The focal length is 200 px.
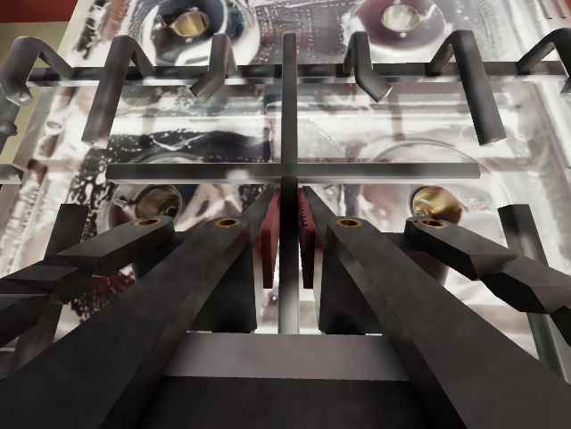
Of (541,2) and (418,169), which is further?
(541,2)

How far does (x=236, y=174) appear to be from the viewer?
0.115 meters

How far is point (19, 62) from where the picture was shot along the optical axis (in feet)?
0.470

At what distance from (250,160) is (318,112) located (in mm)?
92

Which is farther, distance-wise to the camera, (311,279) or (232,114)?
(232,114)

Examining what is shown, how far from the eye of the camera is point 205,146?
0.219 meters

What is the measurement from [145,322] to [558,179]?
12.22 inches

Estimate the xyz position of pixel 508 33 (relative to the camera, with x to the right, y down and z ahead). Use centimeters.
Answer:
(25.1, -20.3, 22.9)

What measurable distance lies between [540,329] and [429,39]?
0.946ft

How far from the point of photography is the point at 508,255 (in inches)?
1.35

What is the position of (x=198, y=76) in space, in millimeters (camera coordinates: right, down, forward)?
(-75, -118, 175)

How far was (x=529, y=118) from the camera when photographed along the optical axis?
0.672 ft

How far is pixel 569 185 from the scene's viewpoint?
180 mm

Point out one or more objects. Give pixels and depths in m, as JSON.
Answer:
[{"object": "black stove grate", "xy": [478, 90], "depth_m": 0.128}]

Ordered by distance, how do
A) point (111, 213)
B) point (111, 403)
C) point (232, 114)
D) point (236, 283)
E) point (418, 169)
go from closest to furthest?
point (111, 403) → point (236, 283) → point (418, 169) → point (111, 213) → point (232, 114)

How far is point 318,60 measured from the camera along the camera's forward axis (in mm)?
244

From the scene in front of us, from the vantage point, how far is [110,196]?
0.207 meters

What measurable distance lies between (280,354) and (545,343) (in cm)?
14.5
